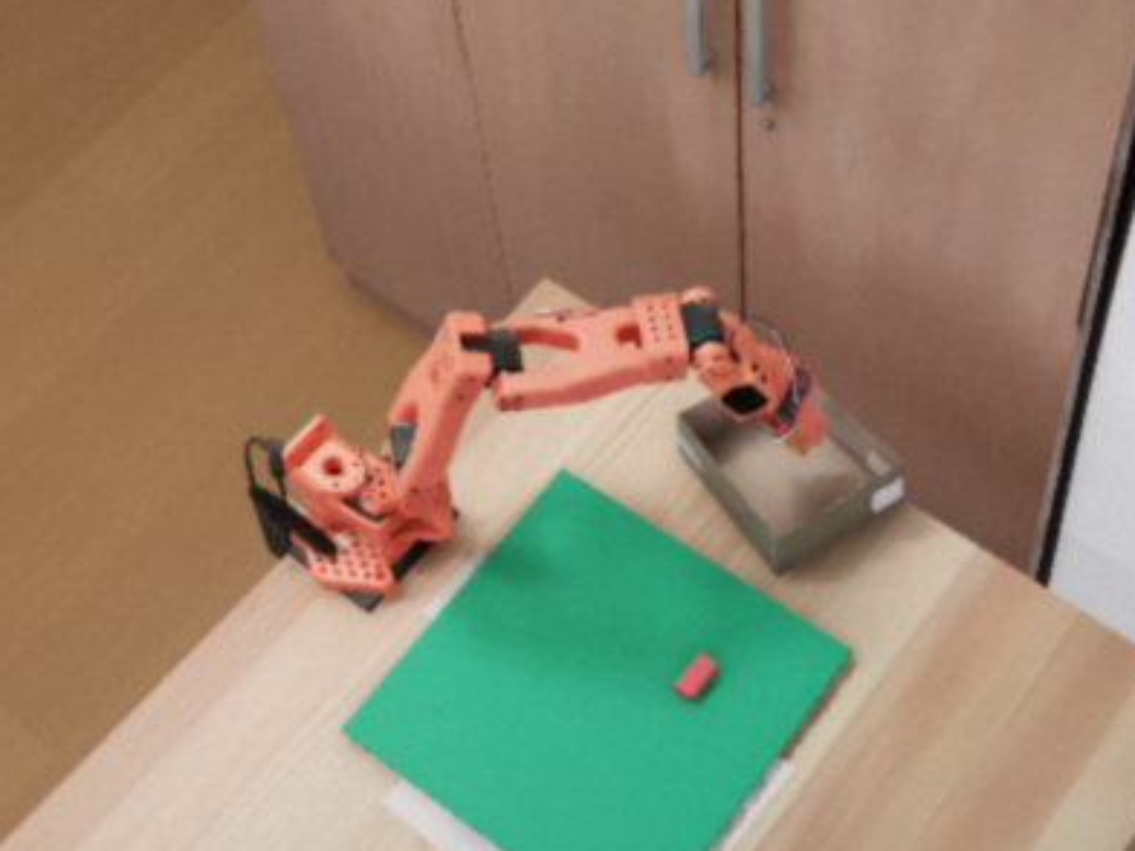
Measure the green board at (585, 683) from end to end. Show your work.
Actual span ≈ 25.3 cm
Opposite edges: (458, 590), (746, 800)
Apparent span = √((746 − 458)² + (800 − 590)²) = 356 px
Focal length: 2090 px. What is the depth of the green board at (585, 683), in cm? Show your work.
Depth = focal length × actual span / apparent span = 2090 × 25.3 / 356 = 148.5 cm
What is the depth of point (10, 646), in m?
2.350
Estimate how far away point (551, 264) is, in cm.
212.0
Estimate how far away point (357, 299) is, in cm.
258.7
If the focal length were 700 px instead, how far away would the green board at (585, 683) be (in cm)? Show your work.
Depth = focal length × actual span / apparent span = 700 × 25.3 / 356 = 49.7 cm
